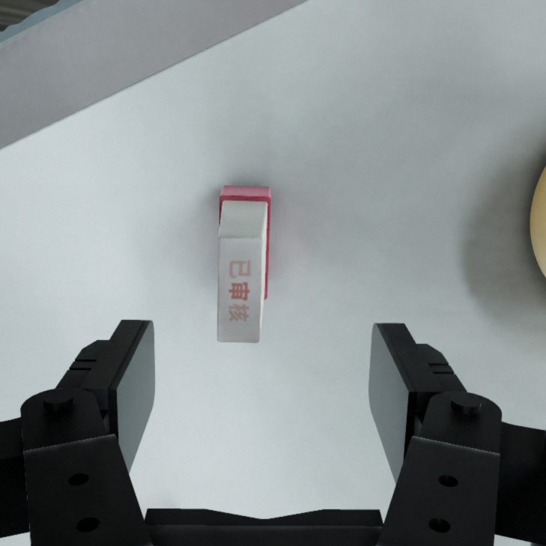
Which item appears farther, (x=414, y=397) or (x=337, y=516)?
(x=414, y=397)

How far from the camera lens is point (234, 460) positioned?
0.913 feet

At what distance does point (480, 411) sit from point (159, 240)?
16.1 cm

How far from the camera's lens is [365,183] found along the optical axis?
0.797ft

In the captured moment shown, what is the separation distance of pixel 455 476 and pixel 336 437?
7.65 inches

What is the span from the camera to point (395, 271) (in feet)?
0.832

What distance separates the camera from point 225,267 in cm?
18.5

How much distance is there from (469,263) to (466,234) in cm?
1.2

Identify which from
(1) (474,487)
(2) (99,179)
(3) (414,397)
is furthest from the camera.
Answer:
(2) (99,179)

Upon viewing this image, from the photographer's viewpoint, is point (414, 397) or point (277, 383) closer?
point (414, 397)

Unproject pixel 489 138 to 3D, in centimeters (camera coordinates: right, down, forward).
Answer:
(7.9, -4.9, 23.8)

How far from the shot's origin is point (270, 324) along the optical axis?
0.260 metres

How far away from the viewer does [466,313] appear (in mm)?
259

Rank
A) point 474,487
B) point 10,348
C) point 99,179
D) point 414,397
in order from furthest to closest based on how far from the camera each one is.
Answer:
point 10,348, point 99,179, point 414,397, point 474,487

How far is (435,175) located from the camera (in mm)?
242

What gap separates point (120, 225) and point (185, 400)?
0.249 ft

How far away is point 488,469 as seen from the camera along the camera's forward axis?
87 millimetres

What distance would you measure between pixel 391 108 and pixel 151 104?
86mm

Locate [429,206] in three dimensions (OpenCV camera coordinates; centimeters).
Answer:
(5.9, -2.5, 24.6)

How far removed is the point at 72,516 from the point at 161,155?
0.177 metres

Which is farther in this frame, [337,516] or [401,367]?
[401,367]

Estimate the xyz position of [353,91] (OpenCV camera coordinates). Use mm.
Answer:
(29, -65, 232)

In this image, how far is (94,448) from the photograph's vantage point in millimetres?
91
